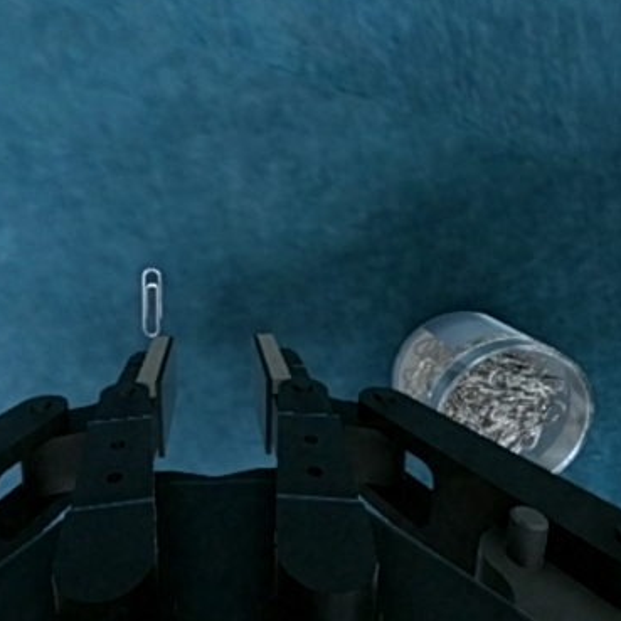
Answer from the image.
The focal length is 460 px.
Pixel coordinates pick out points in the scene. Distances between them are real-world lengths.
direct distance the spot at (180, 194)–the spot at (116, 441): 12 cm
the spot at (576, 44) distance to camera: 19 cm
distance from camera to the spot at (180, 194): 17 cm
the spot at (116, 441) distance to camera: 8 cm
